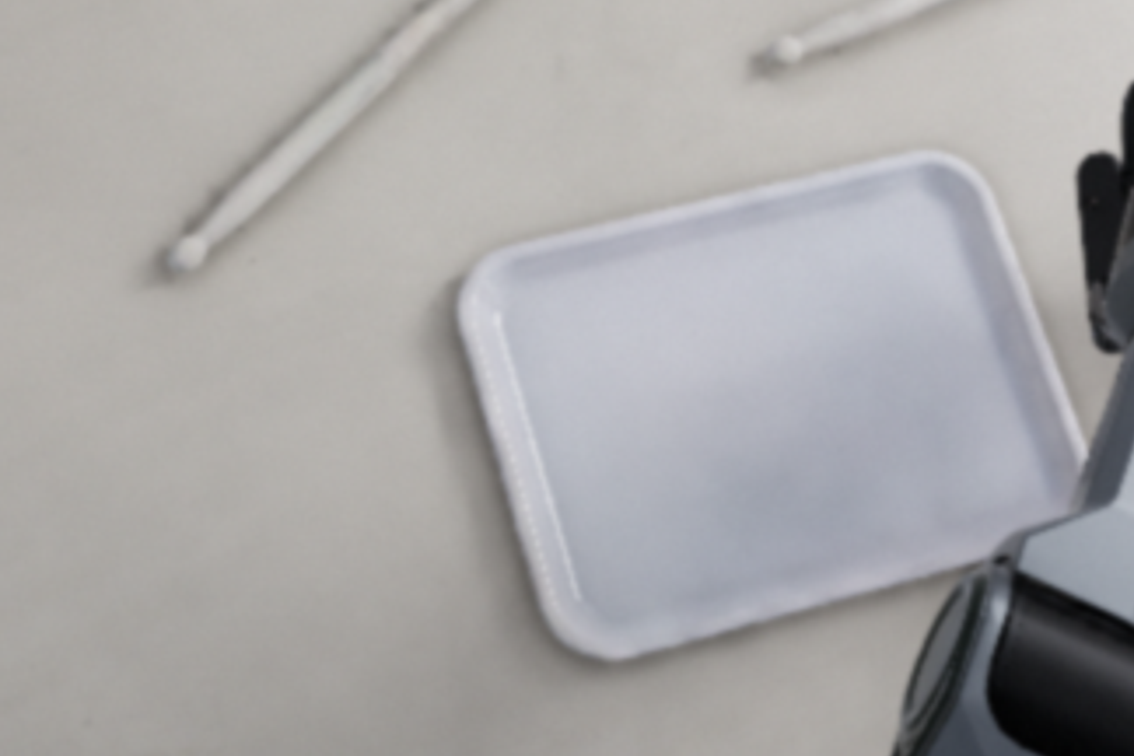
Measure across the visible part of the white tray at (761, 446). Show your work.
True span: about 26.2 cm
Opposite edges: (501, 471), (1039, 321)
Span in the image = sqrt((1039 - 501)^2 + (471 - 321)^2) = 559 px
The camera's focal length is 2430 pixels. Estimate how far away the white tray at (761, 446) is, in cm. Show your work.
Distance = focal length * true span / span in the image = 2430 * 26.2 / 559 = 113.9 cm
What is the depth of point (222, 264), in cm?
110.1
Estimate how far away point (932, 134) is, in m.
1.176
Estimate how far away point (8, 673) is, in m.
1.021
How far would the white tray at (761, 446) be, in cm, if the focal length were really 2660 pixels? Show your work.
Distance = focal length * true span / span in the image = 2660 * 26.2 / 559 = 124.7 cm
